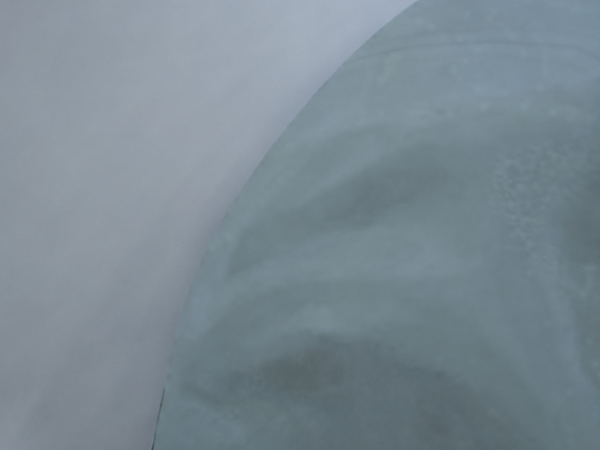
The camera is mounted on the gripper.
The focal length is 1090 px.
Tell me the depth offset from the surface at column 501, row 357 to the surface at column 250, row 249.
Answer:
~3 centimetres.
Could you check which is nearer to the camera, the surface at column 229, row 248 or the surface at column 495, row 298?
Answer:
The surface at column 495, row 298.
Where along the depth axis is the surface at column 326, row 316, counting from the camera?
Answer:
~13 centimetres.
